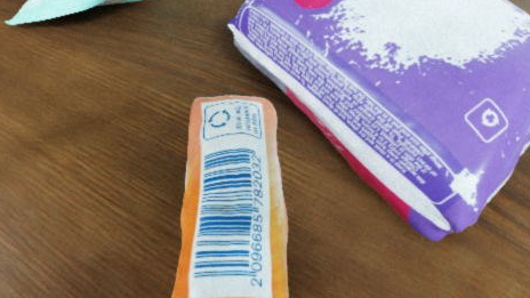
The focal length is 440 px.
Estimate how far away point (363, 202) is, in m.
0.150
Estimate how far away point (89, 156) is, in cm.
16.5
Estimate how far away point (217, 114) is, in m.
0.094
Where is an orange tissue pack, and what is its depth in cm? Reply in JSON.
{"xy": [234, 226], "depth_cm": 7.9}
